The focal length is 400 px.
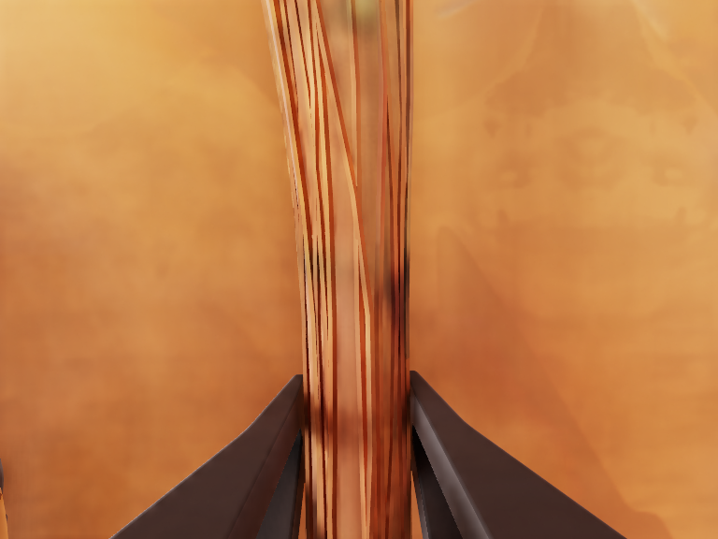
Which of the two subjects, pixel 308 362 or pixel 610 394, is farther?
pixel 610 394

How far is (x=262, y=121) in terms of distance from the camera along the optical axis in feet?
0.503

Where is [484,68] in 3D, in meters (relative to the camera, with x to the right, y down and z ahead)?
(0.048, -0.076, 0.153)

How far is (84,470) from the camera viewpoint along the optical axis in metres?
0.154

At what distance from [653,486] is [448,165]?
0.146 meters

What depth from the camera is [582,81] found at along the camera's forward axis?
15.3 centimetres

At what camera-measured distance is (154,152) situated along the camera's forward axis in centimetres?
15.4

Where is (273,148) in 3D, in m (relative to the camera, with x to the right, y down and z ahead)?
(-0.033, -0.046, 0.153)

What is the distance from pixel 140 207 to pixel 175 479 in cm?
10.5

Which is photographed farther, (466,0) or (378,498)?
(466,0)

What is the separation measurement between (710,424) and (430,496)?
0.428 ft

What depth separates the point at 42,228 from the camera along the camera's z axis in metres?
0.154

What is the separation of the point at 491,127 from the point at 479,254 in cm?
4.9

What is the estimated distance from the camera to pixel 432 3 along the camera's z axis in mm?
153

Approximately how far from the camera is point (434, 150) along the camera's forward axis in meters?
0.153

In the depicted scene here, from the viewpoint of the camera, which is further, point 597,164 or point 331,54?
point 597,164

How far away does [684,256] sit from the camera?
0.501 feet
